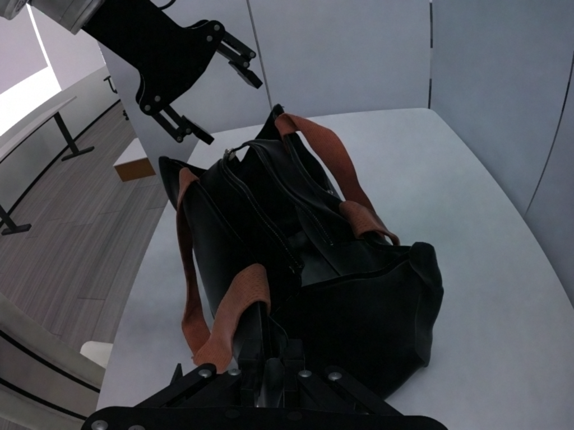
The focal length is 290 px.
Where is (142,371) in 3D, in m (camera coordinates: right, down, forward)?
(-0.169, 0.183, 0.273)

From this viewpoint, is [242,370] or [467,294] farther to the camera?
[467,294]

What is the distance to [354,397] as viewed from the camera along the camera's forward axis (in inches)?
2.87

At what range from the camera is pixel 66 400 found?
36.7 centimetres

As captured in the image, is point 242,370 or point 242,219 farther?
point 242,219

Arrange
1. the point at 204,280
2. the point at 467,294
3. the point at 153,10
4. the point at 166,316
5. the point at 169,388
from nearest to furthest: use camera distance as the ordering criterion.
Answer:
the point at 169,388 < the point at 153,10 < the point at 204,280 < the point at 467,294 < the point at 166,316

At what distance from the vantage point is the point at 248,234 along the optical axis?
0.167m

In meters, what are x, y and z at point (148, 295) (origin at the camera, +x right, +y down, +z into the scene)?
(-0.191, 0.111, 0.355)

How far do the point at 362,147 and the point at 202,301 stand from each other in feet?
1.296

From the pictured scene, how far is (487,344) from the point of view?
230mm

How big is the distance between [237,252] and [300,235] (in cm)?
23.5

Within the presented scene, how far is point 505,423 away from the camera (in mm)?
164

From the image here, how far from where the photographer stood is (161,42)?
0.540 ft

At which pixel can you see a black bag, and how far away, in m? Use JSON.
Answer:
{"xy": [342, 331], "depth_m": 0.172}

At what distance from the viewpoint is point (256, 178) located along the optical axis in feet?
1.011

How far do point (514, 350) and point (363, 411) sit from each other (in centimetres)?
18.1

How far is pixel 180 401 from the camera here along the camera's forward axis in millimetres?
81

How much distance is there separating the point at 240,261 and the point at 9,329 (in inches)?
19.52
